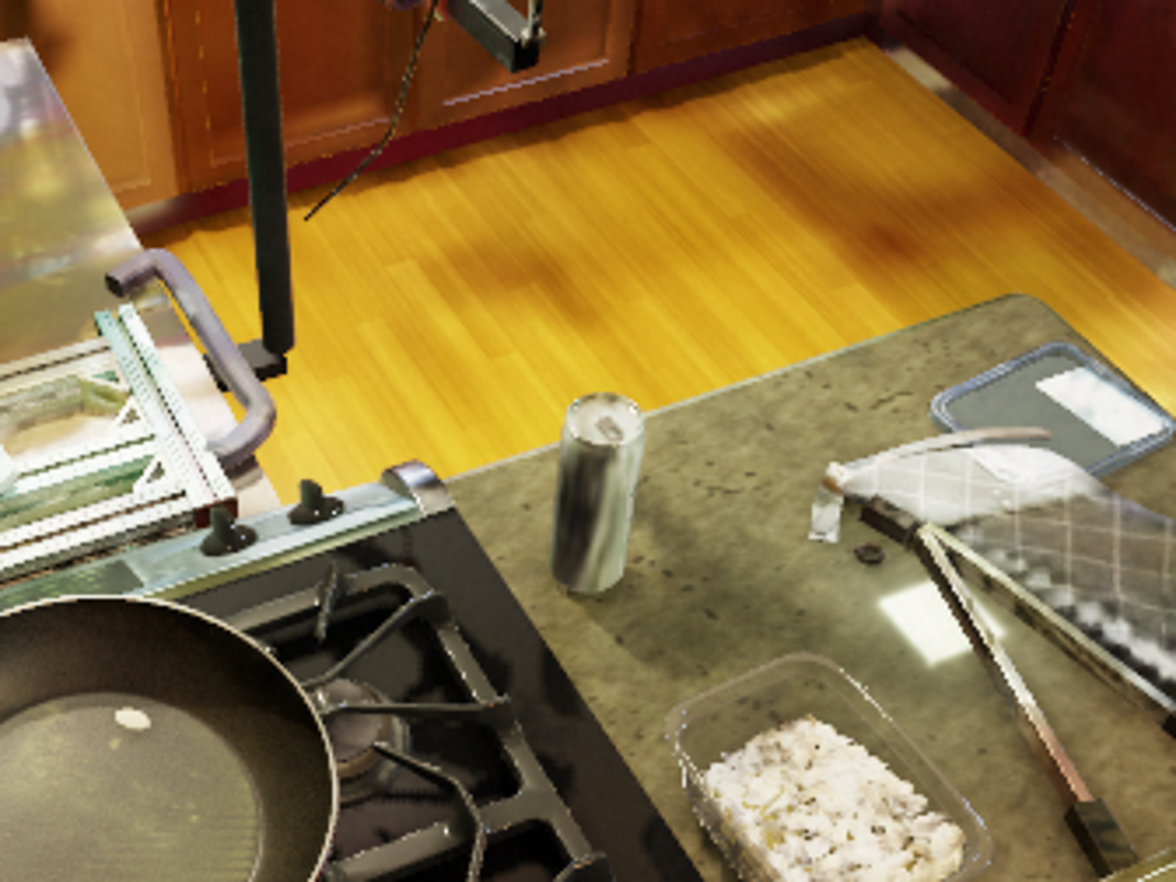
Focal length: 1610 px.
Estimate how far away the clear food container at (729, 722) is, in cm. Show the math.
Physical size: about 13.6 cm
Edge pixels: (731, 861), (906, 730)
Size in the image = sqrt((906 - 731)^2 + (861 - 730)^2) = 219 px
Depth = focal length * physical size / size in the image = 1610 * 13.6 / 219 = 100.0 cm
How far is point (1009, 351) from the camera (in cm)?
133.6
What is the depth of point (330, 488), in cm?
253.8
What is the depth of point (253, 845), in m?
0.720
